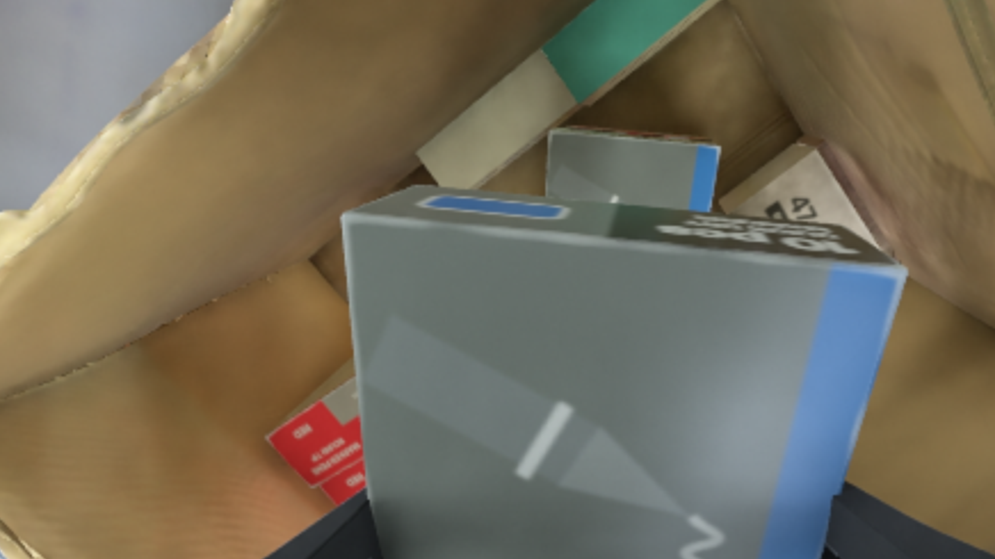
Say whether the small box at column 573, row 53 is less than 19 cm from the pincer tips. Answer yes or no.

no

